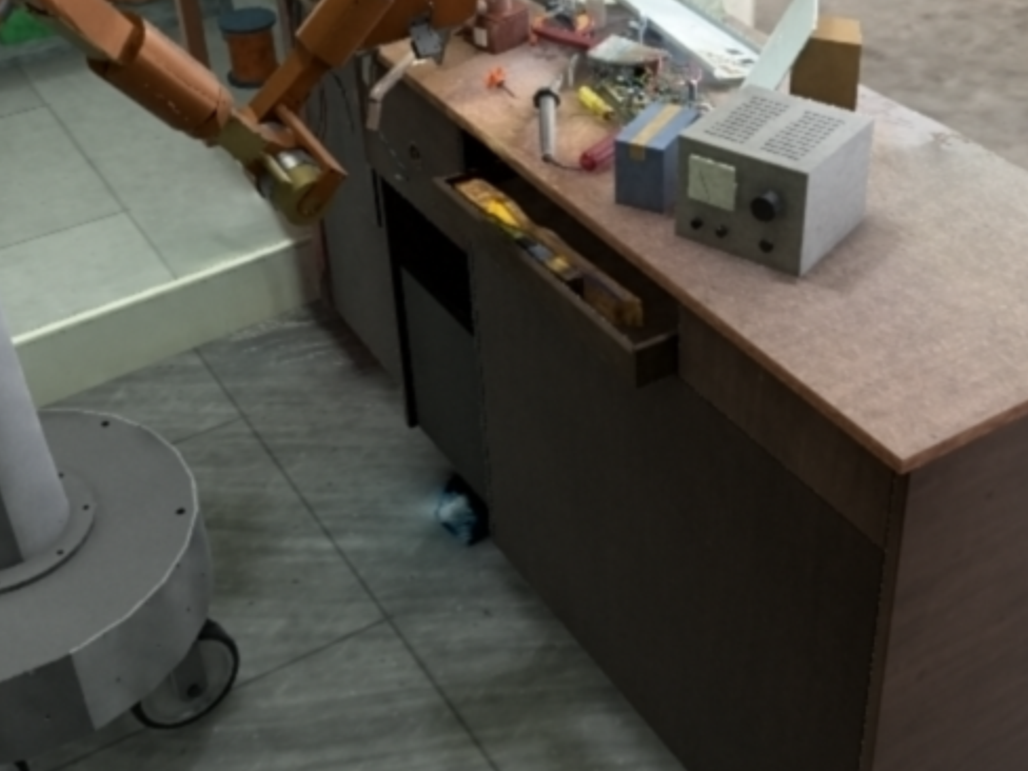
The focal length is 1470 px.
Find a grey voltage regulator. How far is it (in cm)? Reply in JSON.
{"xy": [778, 163], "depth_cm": 151.9}
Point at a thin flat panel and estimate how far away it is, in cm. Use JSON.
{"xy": [793, 34], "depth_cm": 170.9}
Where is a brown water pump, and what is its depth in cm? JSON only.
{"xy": [502, 34], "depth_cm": 206.0}
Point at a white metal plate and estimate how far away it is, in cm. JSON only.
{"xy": [685, 30], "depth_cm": 204.7}
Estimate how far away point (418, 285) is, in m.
2.421
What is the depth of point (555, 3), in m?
2.166
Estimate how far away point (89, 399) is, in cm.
276.0
